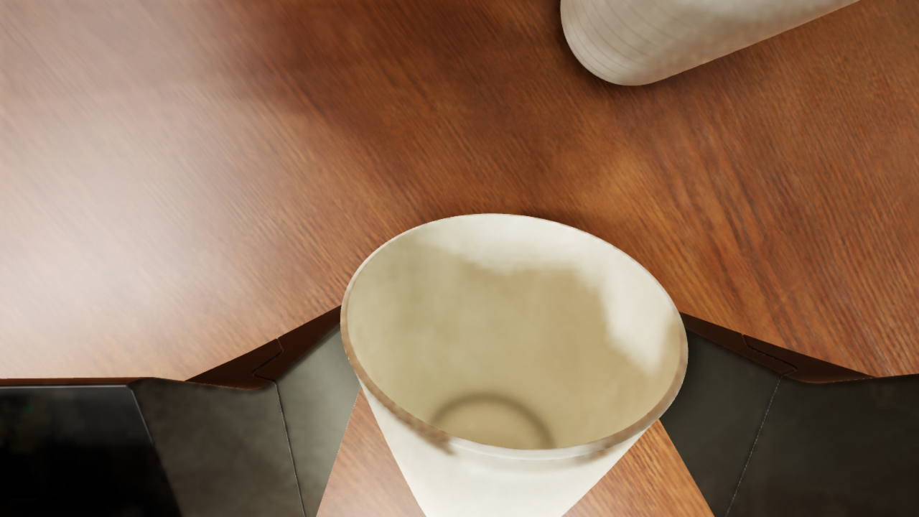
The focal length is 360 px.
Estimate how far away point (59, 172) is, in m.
0.139
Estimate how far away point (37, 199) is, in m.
0.140
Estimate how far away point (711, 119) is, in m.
0.145
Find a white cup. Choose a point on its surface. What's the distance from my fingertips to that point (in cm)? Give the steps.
Where the fingertips would meet: pixel (487, 312), depth ≈ 11.1 cm
White cup: pixel (517, 380), depth ≈ 14.6 cm
Forward = object depth - fingertip depth = 14.6 - 11.1 = 3.5 cm
Right of the fingertips ≈ 1.5 cm
Down from the fingertips ≈ 3.3 cm
Straight-line distance = sqrt(forward^2 + right^2 + down^2) = sqrt(3.5^2 + 1.5^2 + 3.3^2) = 5.0 cm
